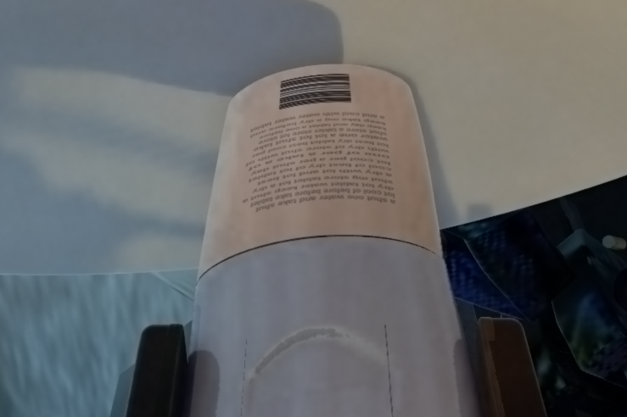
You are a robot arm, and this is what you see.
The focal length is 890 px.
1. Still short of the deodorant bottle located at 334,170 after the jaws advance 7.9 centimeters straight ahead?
no
